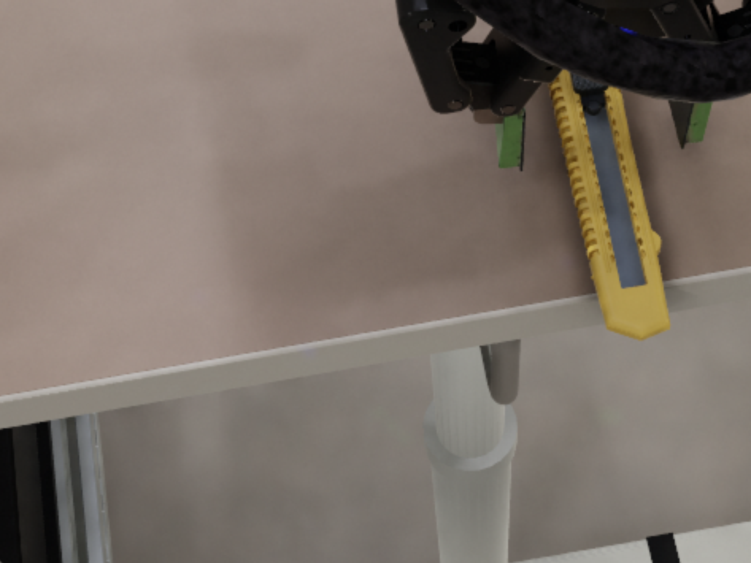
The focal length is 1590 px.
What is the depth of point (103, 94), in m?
0.618
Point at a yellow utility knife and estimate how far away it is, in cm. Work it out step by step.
Position in the image: (613, 248)
Endpoints: (576, 211), (642, 196)
Span in the image = √((642 - 576)² + (211 - 196)²) = 68 px
Real span ≈ 2.4 cm
Distance = focal length × real span / span in the image = 1590 × 2.4 / 68 = 56.1 cm
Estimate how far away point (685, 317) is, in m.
1.528
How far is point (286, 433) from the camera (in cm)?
150.6
